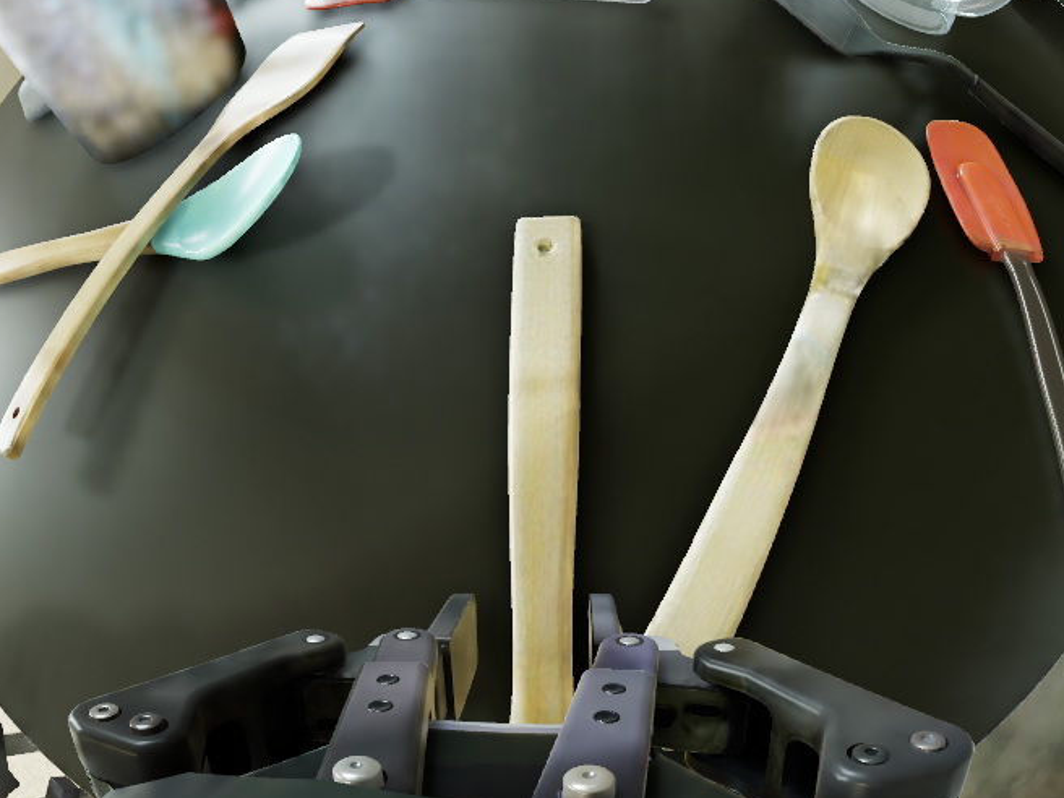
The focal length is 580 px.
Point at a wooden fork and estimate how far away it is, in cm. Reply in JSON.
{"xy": [537, 631], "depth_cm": 16.7}
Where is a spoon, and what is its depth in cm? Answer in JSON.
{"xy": [255, 190], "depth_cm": 20.7}
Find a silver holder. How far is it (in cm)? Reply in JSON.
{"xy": [96, 34], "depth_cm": 16.1}
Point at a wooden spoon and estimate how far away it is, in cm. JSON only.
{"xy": [706, 591], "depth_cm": 16.9}
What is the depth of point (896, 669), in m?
0.17
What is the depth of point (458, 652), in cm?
12.6
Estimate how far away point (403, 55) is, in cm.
25.9
